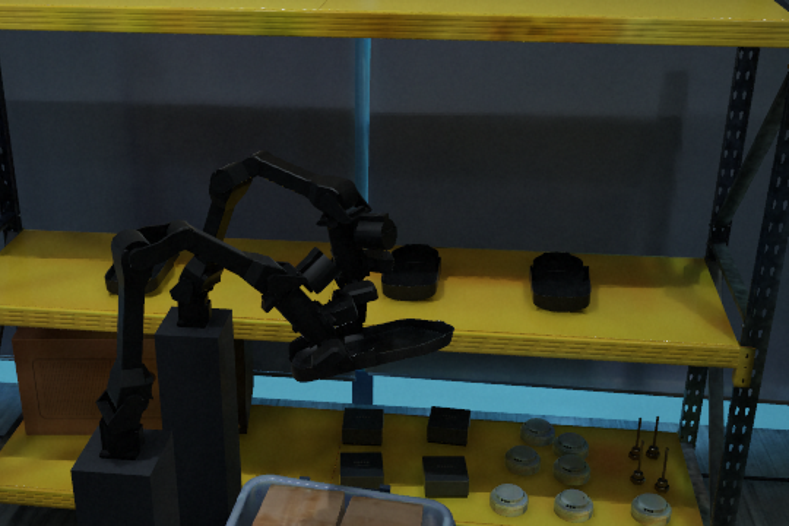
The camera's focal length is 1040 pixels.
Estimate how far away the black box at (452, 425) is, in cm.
286.6
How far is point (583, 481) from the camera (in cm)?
270.6
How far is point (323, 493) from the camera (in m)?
2.170
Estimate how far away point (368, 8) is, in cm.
212.6
